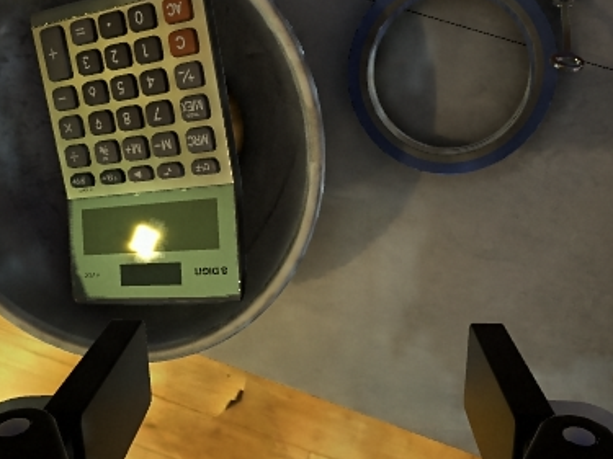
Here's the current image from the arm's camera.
Query: Work out how far the calculator located at (187, 208) is from the camera's viewpoint. (Unit: centimeters)
Result: 28.5
Query: Which is farther from the spot the photo was taken from, point (288, 289) or point (595, 142)?
Result: point (288, 289)
Query: Can you estimate how far the calculator located at (187, 208) is from point (58, 64)? (Unit: centimeters)
Result: 9.3
Query: Give the depth of point (58, 64) relative to the camera. (Unit: centimeters)
Result: 29.6
Query: Kindly provide the distance between point (118, 216) and point (595, 142). (Unit: centimeters)
Result: 23.3
